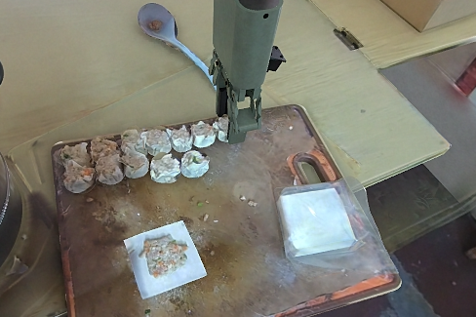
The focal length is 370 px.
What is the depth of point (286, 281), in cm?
42.8
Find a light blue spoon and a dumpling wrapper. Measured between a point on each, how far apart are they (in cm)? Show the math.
Light blue spoon: at (158, 19), depth ≈ 67.2 cm
Dumpling wrapper: at (178, 260), depth ≈ 42.4 cm
Gap across the image ≈ 38.9 cm
Depth gap = 67.2 - 42.4 = 24.8 cm
Straight-line distance = √(gap across the image² + depth gap²) = √(38.9² + 24.8²) = 46.1 cm
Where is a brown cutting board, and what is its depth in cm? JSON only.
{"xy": [220, 225], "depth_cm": 45.8}
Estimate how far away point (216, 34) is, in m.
0.417
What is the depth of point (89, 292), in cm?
40.2
